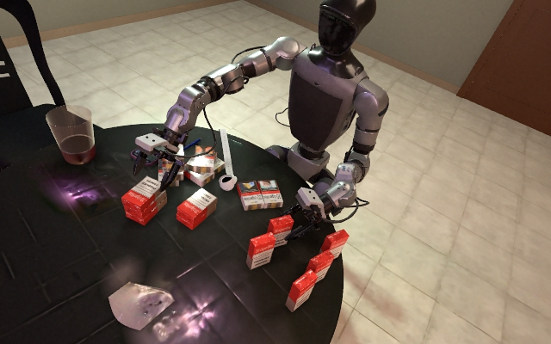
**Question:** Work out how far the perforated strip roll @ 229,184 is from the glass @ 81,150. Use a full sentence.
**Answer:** The 3D distance between the perforated strip roll @ 229,184 and the glass @ 81,150 comes to 41 centimeters.

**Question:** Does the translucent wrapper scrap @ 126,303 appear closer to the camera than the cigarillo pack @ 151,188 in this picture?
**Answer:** Yes.

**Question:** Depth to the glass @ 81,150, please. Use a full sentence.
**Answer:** Seen from the camera, the glass @ 81,150 lies at a depth of 90 centimeters.

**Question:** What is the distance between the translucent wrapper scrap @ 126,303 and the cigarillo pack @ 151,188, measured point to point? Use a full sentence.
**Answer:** Taking depth into account, the translucent wrapper scrap @ 126,303 and the cigarillo pack @ 151,188 are 27 centimeters apart.

